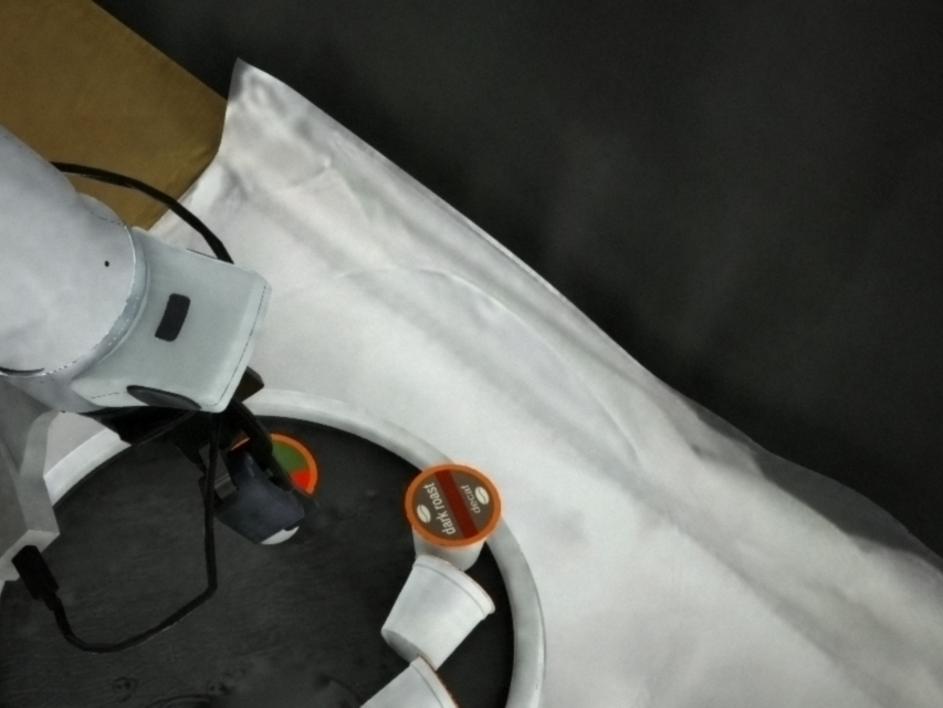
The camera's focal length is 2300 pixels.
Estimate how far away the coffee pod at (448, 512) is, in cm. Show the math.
Physical span: about 4.9 cm
Opposite edges: (405, 497), (492, 528)
Apparent span = sqrt((492 - 405)^2 + (528 - 497)^2) = 92 px
Depth = focal length * physical span / apparent span = 2300 * 4.9 / 92 = 122.5 cm
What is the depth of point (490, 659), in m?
1.203
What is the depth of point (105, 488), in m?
1.250
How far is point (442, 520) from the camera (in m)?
1.199
